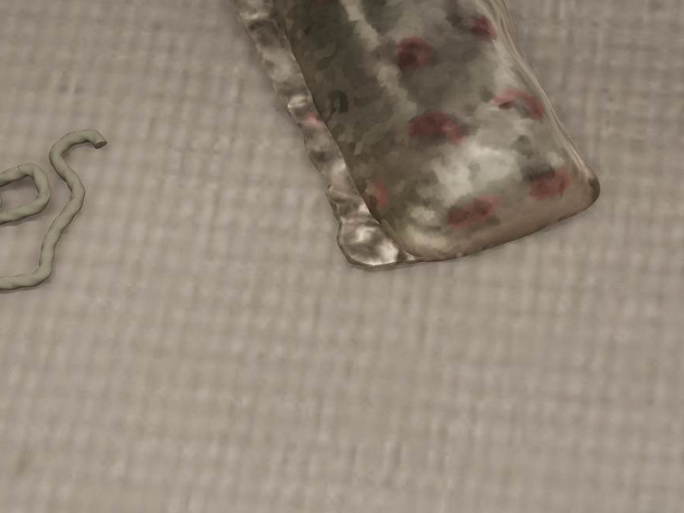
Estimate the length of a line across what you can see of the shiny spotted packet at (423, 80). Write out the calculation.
Actual size ≈ 9.2 cm
Endpoints: (302, 134), (517, 39)
Size in the image = sqrt((517 - 302)^2 + (134 - 39)^2) = 235 px
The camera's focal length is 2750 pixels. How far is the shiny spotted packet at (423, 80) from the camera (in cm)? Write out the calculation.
Distance from the camera = focal length * actual size / size in the image = 2750 * 9.2 / 235 = 107.7 cm
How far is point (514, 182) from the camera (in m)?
1.02
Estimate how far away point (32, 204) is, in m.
1.04
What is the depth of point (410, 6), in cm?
105.1
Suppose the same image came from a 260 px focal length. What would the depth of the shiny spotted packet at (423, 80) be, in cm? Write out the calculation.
Distance from the camera = focal length * actual size / size in the image = 260 * 9.2 / 235 = 10.2 cm
